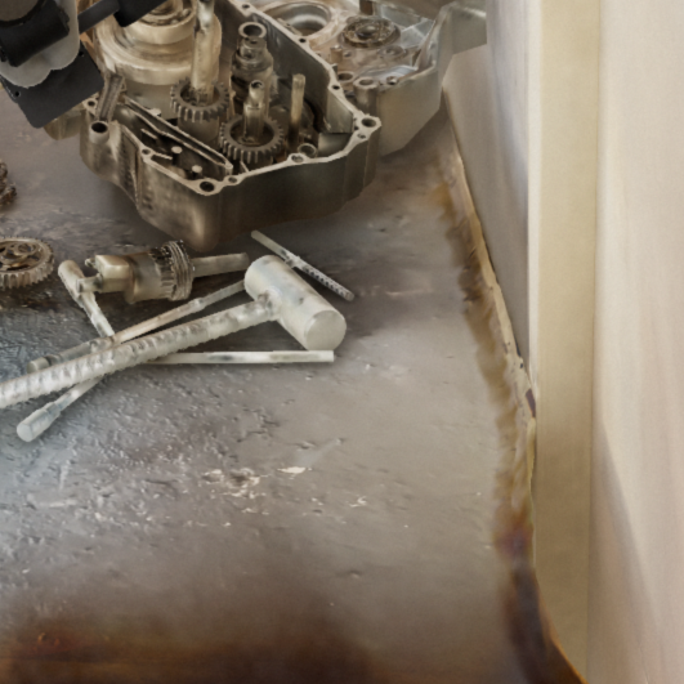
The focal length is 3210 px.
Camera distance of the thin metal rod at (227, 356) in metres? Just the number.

2.49

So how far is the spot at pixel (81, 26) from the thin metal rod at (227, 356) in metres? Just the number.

0.28

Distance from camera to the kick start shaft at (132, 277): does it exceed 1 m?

yes

